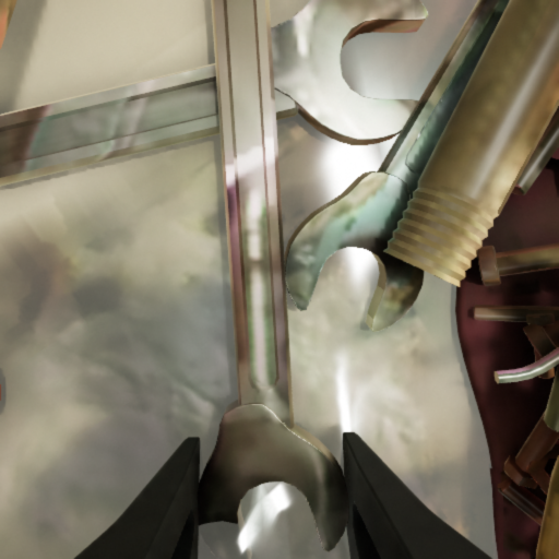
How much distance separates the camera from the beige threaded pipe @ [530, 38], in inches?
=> 3.0 inches
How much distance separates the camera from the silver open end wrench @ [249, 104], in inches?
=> 3.6 inches
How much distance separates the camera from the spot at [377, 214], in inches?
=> 3.7 inches
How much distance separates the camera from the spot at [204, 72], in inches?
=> 3.7 inches
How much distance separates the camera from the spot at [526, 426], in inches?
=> 4.0 inches
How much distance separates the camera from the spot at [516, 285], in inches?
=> 3.8 inches
